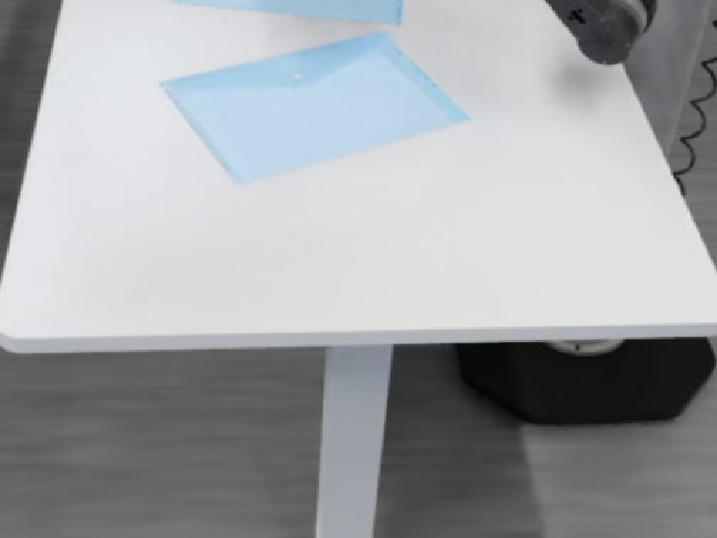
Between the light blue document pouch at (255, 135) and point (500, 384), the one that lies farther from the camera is point (500, 384).
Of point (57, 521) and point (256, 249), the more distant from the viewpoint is point (57, 521).
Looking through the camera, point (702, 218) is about 8.7 feet away.
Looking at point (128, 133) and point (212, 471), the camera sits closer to point (128, 133).
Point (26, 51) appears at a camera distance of 9.8 feet.
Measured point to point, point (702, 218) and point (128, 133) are 5.2 feet apart.
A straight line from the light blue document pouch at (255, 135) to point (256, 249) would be 0.7 feet long.
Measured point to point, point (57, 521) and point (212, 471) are 0.9 feet apart.
